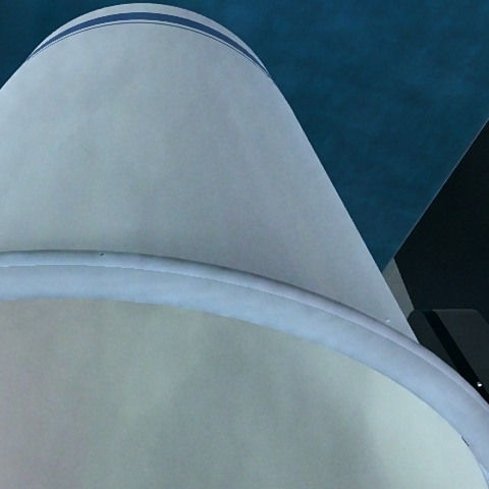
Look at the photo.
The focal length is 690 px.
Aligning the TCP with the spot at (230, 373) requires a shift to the right.
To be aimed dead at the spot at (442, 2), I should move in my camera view up.
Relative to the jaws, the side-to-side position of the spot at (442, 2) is 9 centimeters right.
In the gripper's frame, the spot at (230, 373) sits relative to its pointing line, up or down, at 2 centimeters down.
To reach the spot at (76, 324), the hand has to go left.
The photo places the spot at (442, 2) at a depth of 21 centimeters.
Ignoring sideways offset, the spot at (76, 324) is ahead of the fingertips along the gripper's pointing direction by 3 centimeters.
